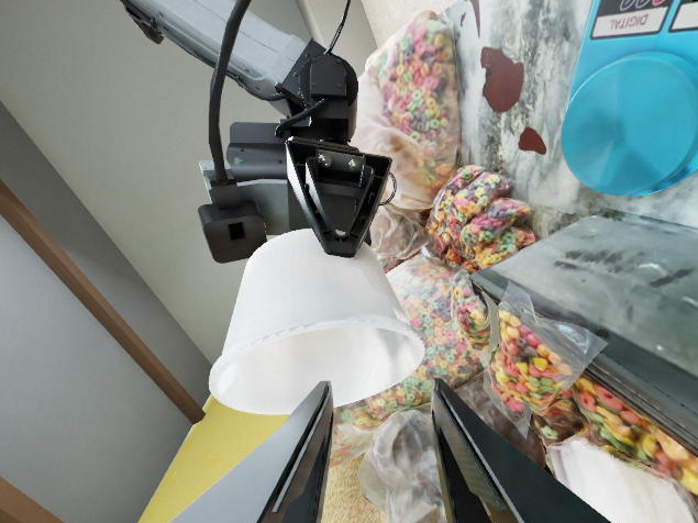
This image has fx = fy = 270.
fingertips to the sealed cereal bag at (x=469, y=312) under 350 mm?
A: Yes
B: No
A
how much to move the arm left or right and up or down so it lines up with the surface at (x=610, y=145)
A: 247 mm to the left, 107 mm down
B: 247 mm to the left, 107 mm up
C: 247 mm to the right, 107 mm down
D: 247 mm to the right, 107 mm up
D
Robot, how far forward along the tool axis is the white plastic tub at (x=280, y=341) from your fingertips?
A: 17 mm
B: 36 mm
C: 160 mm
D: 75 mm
D
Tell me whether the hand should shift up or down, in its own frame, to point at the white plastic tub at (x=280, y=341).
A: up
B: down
B
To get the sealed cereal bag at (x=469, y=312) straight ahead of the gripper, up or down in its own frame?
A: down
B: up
A
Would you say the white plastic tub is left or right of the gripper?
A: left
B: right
A
